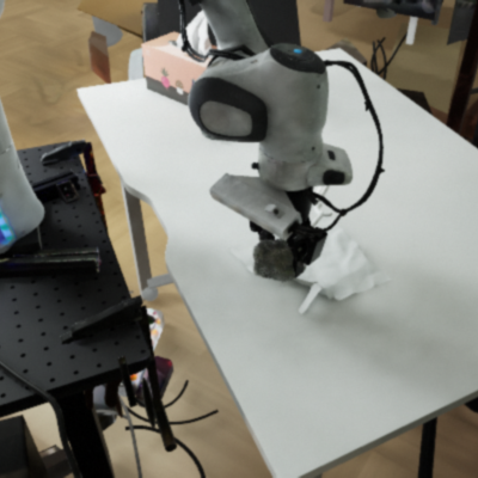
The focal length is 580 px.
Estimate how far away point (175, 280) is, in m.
1.01
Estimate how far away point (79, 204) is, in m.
1.10
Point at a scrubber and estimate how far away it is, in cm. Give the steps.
Location: (275, 259)
Opposite edges: (273, 240), (273, 278)
Size in the image = 278 − 240 = 38 px
True size ≈ 5.9 cm
Depth = focal length × true size / size in the image = 580 × 5.9 / 38 = 90.1 cm
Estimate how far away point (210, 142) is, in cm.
135.6
